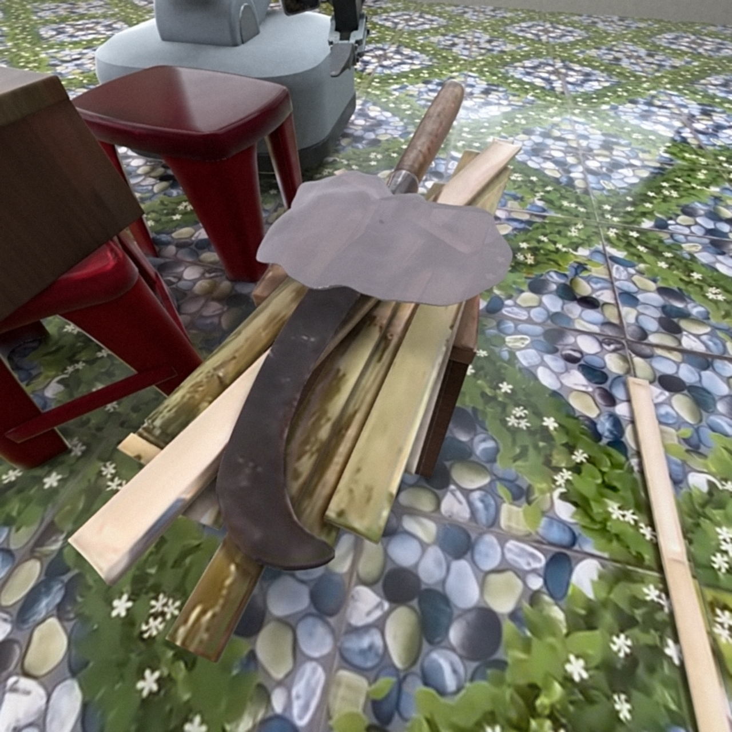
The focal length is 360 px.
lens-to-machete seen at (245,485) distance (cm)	21.8
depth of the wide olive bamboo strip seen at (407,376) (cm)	27.8
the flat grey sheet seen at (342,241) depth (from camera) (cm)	27.6
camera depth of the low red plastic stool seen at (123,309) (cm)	43.7
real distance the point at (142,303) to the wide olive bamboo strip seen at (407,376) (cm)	37.2
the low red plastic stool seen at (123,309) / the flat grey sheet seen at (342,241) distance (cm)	32.4
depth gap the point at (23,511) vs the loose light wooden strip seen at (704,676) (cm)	9.4
